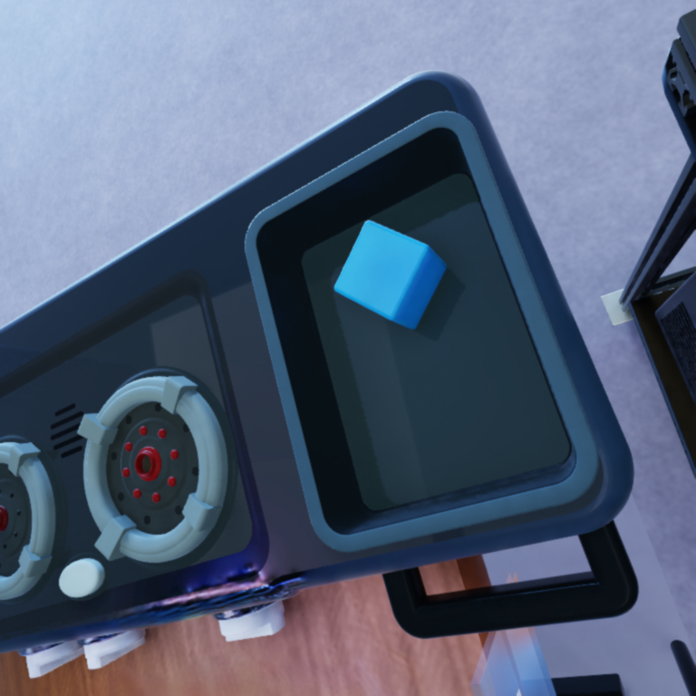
Which of the blue cube at x=381, y=256 and the white stove button at x=73, y=582 is at the greater distance from the camera? Tell me briefly.
Probably the white stove button.
Of the stove knob at x=48, y=660 and point x=447, y=101, which sits deeper in the scene? Tell me briefly.
I'd go with the stove knob at x=48, y=660.
distance from camera to point x=359, y=207 (cm)? Tell me briefly.
Roughly 21.2 cm from the viewpoint.
How far apart, point to point, are the white stove button at x=73, y=582 and the stove knob at x=48, y=660 (cm)? Tell me briefly.
Somewhere around 6.7 cm.
Report the depth value at point x=545, y=621. Answer in cm. Tell me briefly.
It's 15.5 cm away.
Point x=14, y=398 or point x=168, y=385: which one is farther away from the camera? Tell me briefly.
It's point x=14, y=398.
